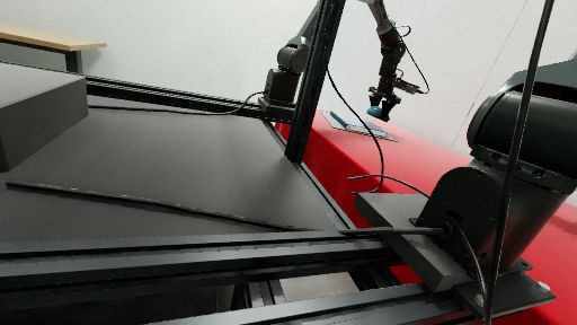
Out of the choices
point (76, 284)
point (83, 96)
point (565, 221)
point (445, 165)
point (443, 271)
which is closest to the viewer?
point (76, 284)

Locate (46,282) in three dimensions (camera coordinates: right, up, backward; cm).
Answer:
(-15.4, -7.7, -15.6)

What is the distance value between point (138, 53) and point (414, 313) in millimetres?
2361

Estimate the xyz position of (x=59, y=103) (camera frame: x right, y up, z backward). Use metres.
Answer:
(-0.330, 0.085, -0.351)

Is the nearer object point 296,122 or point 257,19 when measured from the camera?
point 296,122

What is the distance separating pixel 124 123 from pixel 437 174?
0.713 metres

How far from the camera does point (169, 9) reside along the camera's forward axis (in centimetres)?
185.9

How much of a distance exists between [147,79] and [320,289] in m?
2.031

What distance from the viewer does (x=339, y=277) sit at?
122.9cm

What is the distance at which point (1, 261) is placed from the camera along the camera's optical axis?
0.519ft

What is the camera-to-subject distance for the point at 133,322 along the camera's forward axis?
1.184 feet

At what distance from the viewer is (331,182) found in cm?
63.9

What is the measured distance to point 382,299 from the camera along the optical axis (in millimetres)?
193

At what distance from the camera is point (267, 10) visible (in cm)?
206.1

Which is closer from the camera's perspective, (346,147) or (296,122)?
(296,122)

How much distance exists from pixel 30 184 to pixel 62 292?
15.1 centimetres

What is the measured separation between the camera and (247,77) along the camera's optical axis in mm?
2245

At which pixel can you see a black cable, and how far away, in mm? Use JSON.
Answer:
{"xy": [229, 216], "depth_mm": 271}
